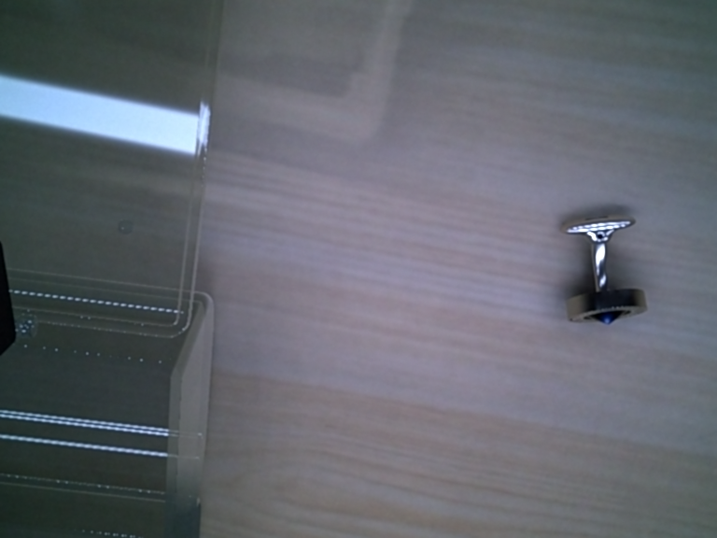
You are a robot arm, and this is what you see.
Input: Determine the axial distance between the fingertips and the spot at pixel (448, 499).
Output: ~9.7cm
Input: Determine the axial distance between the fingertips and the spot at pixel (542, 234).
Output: ~9.8cm
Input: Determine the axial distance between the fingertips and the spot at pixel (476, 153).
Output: ~9.7cm
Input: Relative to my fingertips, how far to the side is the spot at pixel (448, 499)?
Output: right 1.4cm
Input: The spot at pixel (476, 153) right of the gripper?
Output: yes
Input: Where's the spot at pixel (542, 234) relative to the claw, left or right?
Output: right
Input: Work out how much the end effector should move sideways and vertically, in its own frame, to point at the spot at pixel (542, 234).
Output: right 3.2cm / down 2.8cm
